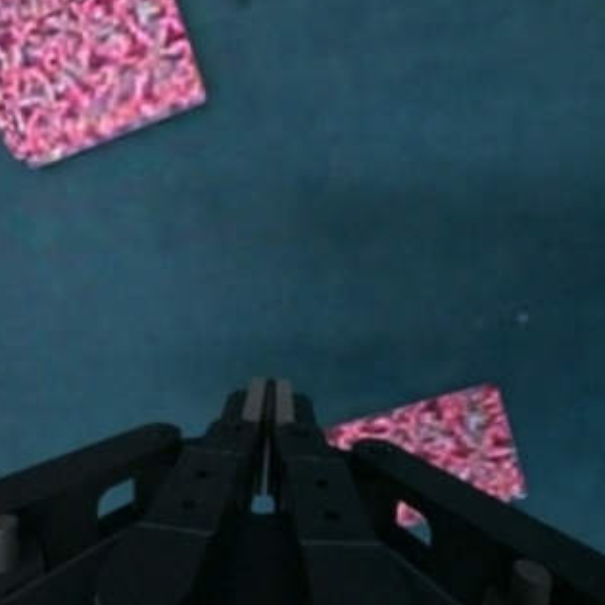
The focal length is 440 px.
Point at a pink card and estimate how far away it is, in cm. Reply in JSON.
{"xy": [141, 70], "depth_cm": 18.6}
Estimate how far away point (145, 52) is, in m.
0.185
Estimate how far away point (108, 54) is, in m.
0.186
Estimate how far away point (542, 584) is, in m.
0.066
